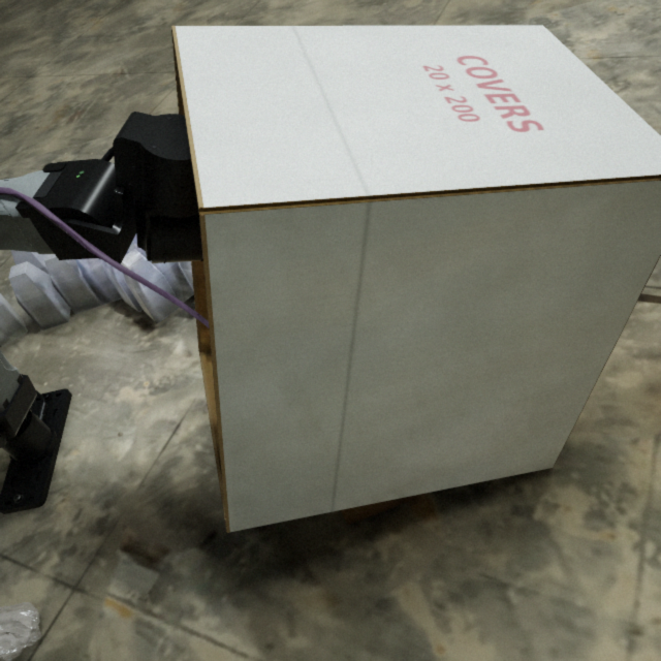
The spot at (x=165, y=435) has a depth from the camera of 918 millimetres.
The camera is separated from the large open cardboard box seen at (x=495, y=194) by 443 millimetres.
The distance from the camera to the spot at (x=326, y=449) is 593 millimetres.
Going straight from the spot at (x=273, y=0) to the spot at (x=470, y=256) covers 1735 millimetres.
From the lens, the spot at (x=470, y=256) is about 477 millimetres away.
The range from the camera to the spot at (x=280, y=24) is 1786 millimetres.
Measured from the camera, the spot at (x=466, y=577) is 688 millimetres away.
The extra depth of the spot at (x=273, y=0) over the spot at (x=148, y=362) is 890 millimetres.
